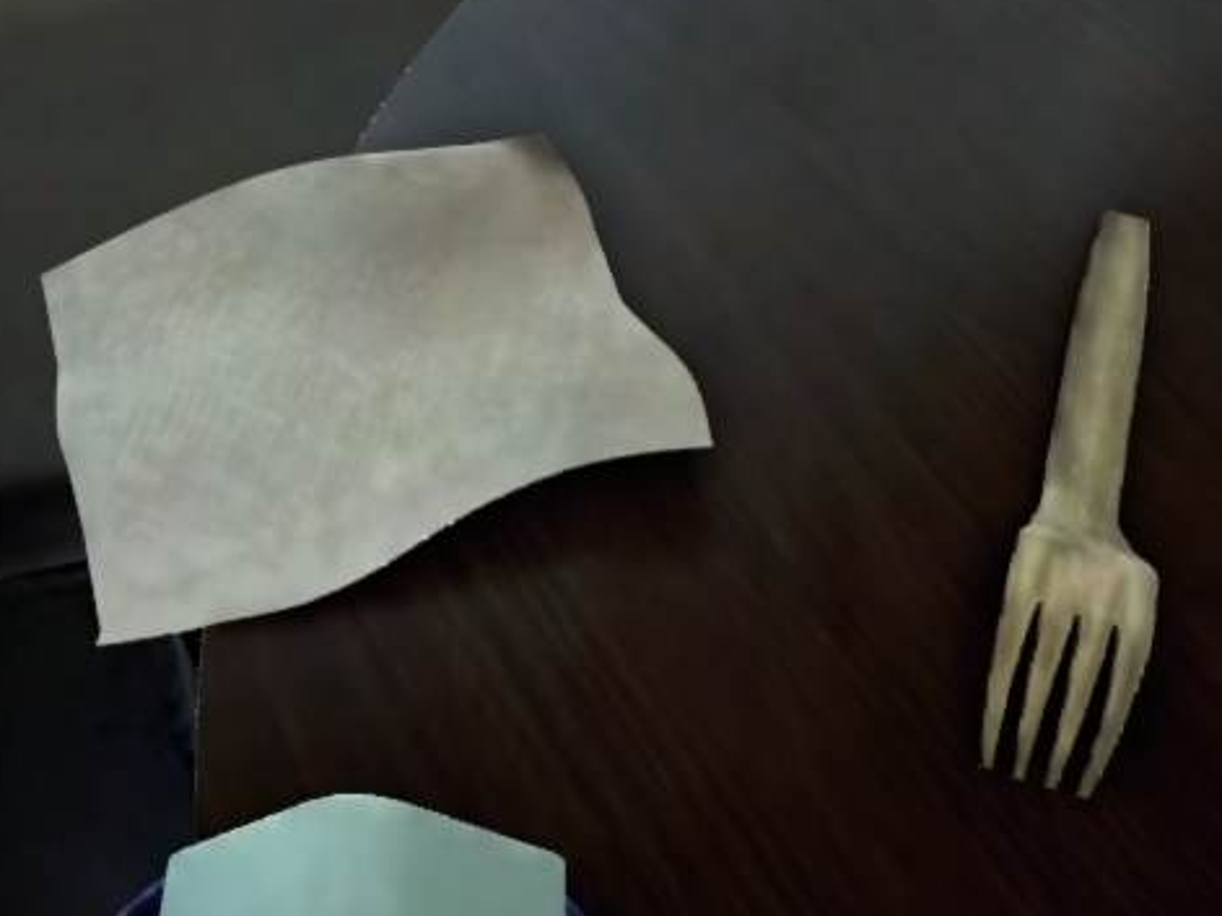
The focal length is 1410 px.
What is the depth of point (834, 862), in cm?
24.4
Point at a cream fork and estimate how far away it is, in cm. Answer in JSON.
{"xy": [1083, 569], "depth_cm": 26.2}
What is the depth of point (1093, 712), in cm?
26.1
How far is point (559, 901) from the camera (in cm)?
17.8
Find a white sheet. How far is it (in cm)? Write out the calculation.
Location: (406, 367)
Endpoints: (68, 471), (606, 264)
Size in pixels = sqrt((606 - 68)^2 + (471 - 264)^2) = 576 px
Physical size ≈ 12.2 cm
Distance from the camera = focal length * physical size / size in pixels = 1410 * 12.2 / 576 = 29.9 cm
